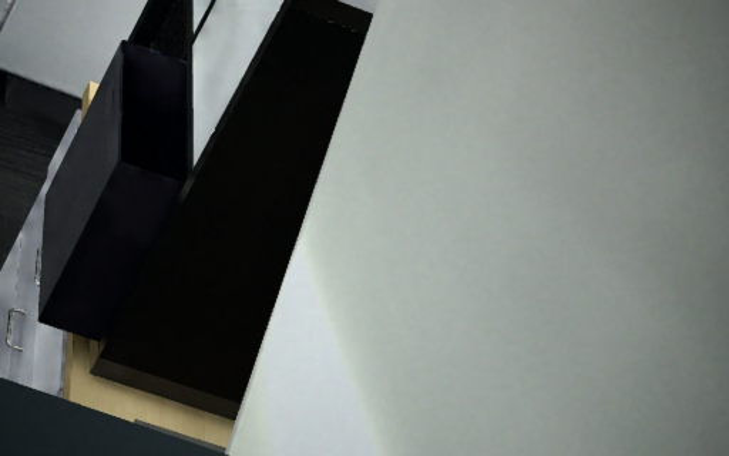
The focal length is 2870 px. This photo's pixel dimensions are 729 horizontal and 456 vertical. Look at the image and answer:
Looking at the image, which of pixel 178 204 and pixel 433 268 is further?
pixel 178 204

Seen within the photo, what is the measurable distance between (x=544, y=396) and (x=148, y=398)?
6.067 ft

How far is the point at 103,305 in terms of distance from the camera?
4363mm

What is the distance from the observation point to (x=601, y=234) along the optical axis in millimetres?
2655

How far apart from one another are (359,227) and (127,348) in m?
1.09

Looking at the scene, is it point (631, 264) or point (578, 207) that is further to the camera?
point (578, 207)

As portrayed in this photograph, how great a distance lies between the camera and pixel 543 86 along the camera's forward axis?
9.641 ft

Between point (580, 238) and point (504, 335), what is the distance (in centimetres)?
15.1

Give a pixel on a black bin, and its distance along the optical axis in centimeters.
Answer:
(126, 113), 455.1 centimeters

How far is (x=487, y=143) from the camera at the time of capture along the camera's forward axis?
3037 mm

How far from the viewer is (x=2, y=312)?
5079mm

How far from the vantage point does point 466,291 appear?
2942 mm

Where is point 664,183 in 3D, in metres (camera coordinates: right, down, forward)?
(0.267, -0.040, 2.560)

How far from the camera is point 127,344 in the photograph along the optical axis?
4.36m

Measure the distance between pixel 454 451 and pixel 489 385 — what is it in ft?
0.25

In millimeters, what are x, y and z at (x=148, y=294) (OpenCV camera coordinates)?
(-324, 99, 4305)

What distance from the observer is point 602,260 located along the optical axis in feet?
8.63

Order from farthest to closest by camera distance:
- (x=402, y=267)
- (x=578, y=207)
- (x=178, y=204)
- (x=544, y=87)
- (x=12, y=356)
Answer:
(x=12, y=356)
(x=178, y=204)
(x=402, y=267)
(x=544, y=87)
(x=578, y=207)
